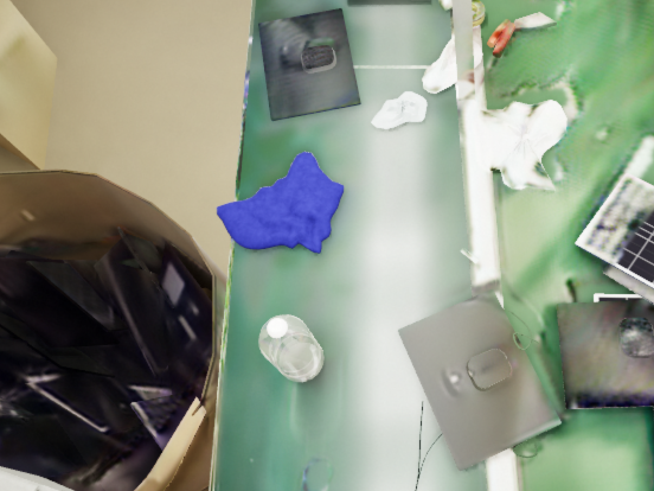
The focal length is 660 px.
Query: How far is the spot at pixel column 598, row 387 to the spot at pixel column 211, row 337 in millimetres? Spell it out.
Result: Eight hundred forty-two millimetres
Query: Quick one: depth of the spot at pixel column 235, row 274 in millimetres? Spell it out.
Result: One thousand one hundred thirty-one millimetres
Query: How far from the camera would you say the spot at pixel column 646, row 154 is in millimetres? Spell it out.
Result: One thousand ninety-two millimetres
Query: Need the closer of the spot at pixel column 215, row 193 and the spot at pixel column 211, row 337 to the camera.
Result: The spot at pixel column 211, row 337
